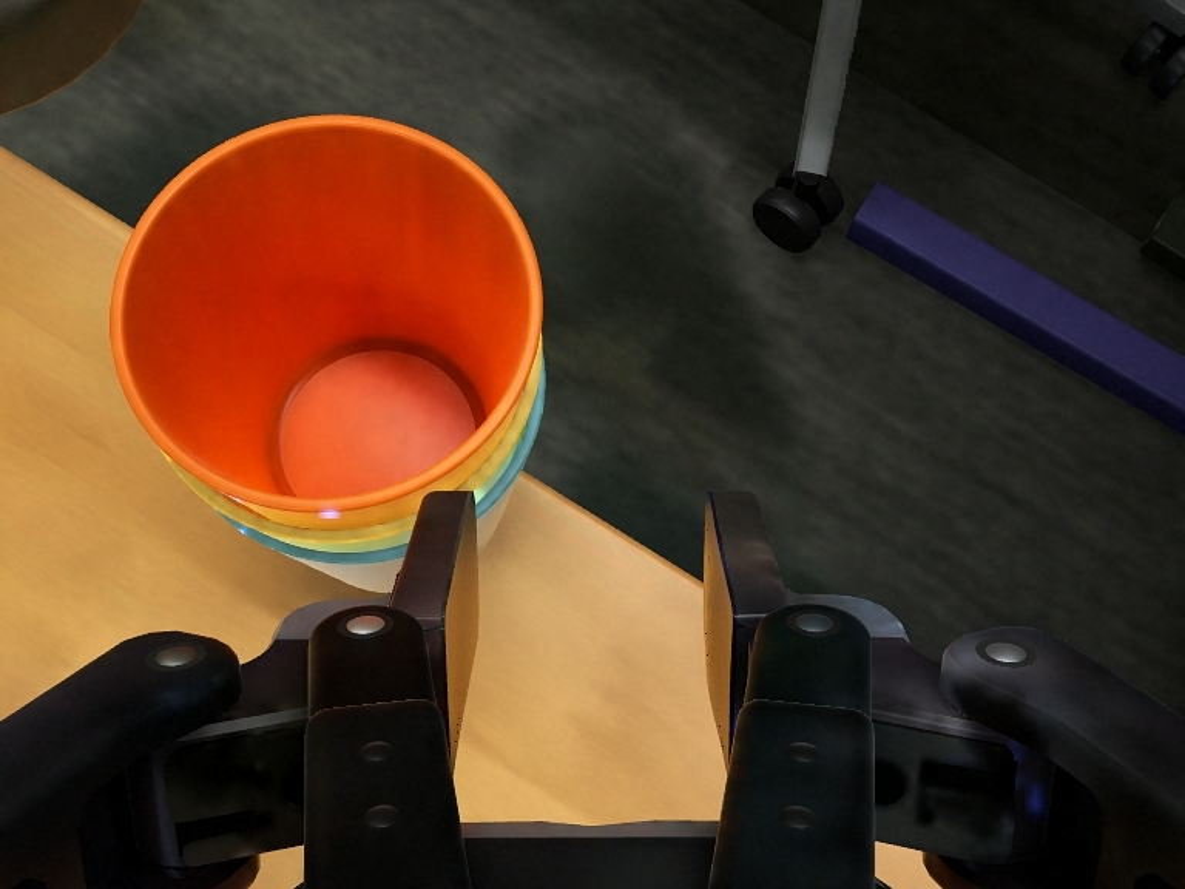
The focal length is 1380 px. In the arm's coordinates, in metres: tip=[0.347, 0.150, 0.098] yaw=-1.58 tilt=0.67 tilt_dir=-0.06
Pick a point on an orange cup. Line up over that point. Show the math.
Orange cup: pixel (343, 377)
Where the gripper would land: (568, 705)
Offset right in the image ≈ -0.055 m
Offset up in the image ≈ 0.072 m
Image right, in the arm's axes = (cos(yaw), sin(yaw)) = (cos(-1.58), sin(-1.58)) = (-0.009, -1.000)
Image up, in the arm's axes = (-sin(yaw), cos(yaw)) = (1.000, -0.009)
Move = offset right × image right + offset up × image up = -0.055 × (-0.009, -1.000) + 0.072 × (1.000, -0.009) = (0.072, 0.054) m
New position = tip + move = (0.347, 0.150) + (0.072, 0.054) = (0.419, 0.204) m
Length of the move = √(0.072² + 0.054²) = 0.090 m
Lined up to begin with (within 0.02 m)? 0.090 ≥ 0.02, so no
